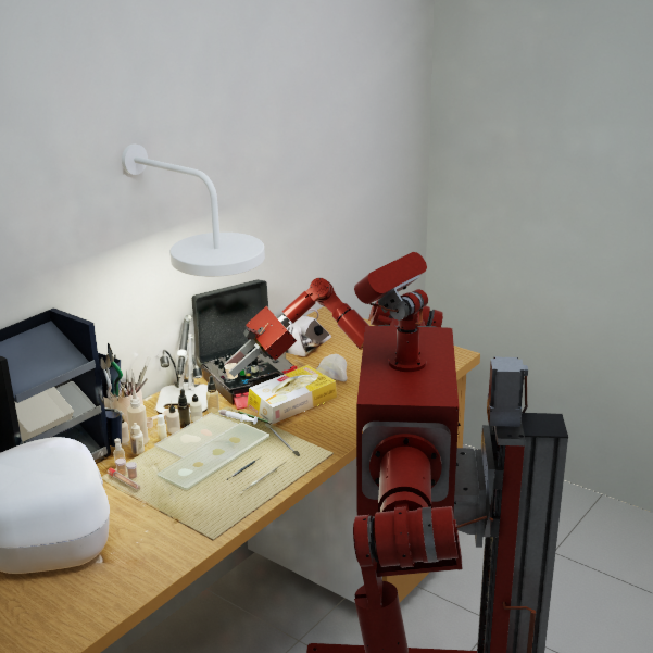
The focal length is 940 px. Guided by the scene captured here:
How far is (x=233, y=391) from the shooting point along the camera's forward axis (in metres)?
2.458

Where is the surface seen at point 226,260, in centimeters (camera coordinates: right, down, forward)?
(-22.5, -14.9, 212.1)

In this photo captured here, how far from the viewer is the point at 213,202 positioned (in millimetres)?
2140

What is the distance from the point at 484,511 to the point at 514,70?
5.725 feet

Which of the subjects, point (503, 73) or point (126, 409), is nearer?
point (126, 409)

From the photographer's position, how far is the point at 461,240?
334.2cm

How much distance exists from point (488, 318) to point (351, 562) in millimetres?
1097

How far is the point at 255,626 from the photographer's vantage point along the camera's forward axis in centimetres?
278.5

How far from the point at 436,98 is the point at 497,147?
276 mm

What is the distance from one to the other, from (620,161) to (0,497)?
2.040 m

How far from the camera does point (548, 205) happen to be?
10.122 feet

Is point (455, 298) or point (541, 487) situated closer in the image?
point (541, 487)

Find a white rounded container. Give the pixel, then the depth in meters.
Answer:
(35, 512), 1.805 meters

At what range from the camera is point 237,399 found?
2.461 m

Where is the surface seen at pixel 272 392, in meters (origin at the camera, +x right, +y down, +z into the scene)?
(-0.141, 0.172, 2.450)

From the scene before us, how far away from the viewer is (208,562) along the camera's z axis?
191.9 centimetres

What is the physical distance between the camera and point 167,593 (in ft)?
6.038

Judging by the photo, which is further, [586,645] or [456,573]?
[456,573]

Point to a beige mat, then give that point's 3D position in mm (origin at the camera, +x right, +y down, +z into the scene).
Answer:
(198,502), at (-282, 388, 2077)
